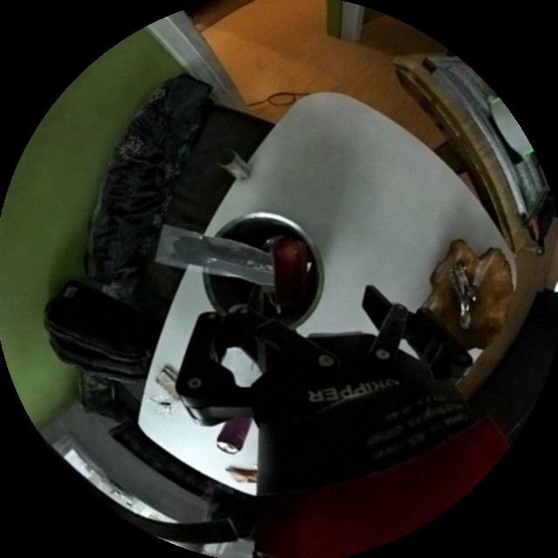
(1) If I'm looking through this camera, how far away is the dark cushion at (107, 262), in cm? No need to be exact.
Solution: 52 centimeters.
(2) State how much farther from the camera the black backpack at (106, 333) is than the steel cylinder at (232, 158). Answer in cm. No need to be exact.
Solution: 22 centimeters.
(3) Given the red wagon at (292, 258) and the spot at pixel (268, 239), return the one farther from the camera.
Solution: The spot at pixel (268, 239).
